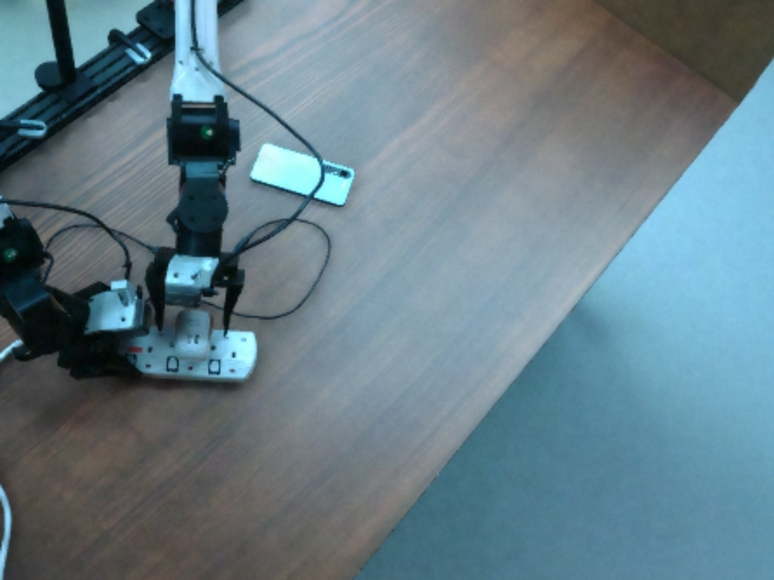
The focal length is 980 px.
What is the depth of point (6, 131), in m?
1.403
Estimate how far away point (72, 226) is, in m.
1.365
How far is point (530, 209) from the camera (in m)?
1.507
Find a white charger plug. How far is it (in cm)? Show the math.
Position in the image: (195, 342)
Edges: (195, 309), (195, 360)
Span in the image = 360 - 309 = 51 px
Physical span ~ 6.9 cm
Depth = focal length * physical span / span in the image = 980 * 6.9 / 51 = 132.6 cm
